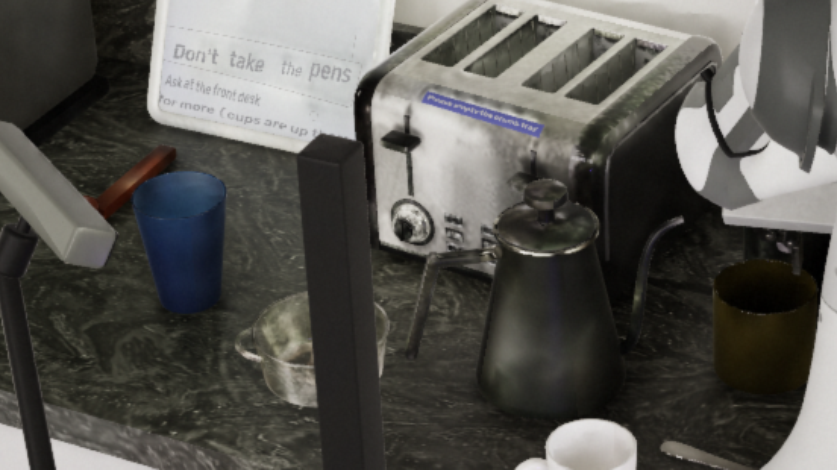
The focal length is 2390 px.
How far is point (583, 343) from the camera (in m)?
2.08
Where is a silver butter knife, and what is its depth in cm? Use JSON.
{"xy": [670, 451], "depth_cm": 203.8}
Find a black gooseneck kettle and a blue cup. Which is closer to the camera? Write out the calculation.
Black gooseneck kettle: at (570, 325), depth ≈ 206.6 cm
Blue cup: at (170, 203), depth ≈ 228.8 cm
Comparison: 206.6 < 228.8
Closer: black gooseneck kettle
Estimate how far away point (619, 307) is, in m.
2.25
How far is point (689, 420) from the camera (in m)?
2.08
